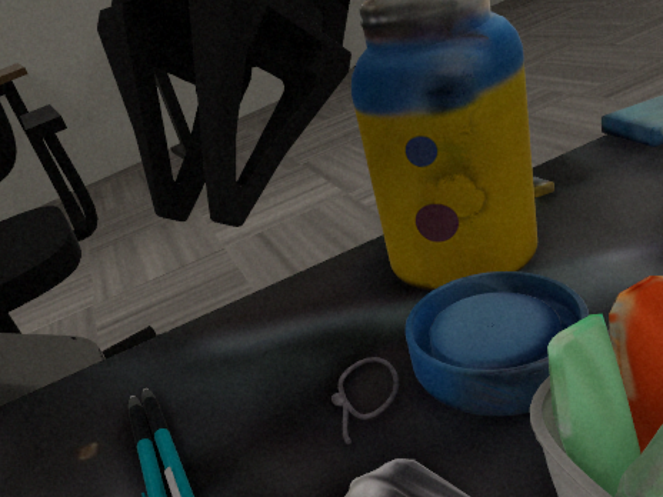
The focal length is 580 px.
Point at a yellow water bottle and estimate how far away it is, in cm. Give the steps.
Pixel: (462, 126)
Endpoints: (363, 147), (527, 110)
Size in the image = √((527 − 363)² + (147 − 110)²) = 168 px
True size ≈ 9.8 cm
Depth = focal length × true size ÷ size in the image = 580 × 9.8 ÷ 168 = 33.8 cm
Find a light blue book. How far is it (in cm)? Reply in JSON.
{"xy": [650, 114], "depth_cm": 48.2}
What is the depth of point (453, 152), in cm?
33.6
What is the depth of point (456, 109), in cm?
32.2
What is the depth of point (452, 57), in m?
0.31
